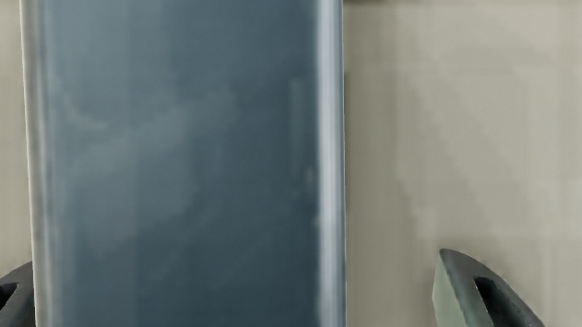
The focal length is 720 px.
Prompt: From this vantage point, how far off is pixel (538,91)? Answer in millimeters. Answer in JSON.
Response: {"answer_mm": 138}

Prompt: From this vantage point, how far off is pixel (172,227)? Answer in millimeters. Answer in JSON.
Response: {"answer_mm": 74}

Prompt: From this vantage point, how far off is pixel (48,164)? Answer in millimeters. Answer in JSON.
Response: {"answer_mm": 73}

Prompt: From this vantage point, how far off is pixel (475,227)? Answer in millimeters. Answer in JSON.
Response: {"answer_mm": 139}

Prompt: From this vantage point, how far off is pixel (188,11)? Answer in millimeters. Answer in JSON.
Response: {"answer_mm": 73}

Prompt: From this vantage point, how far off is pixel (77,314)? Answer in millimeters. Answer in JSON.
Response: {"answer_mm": 74}

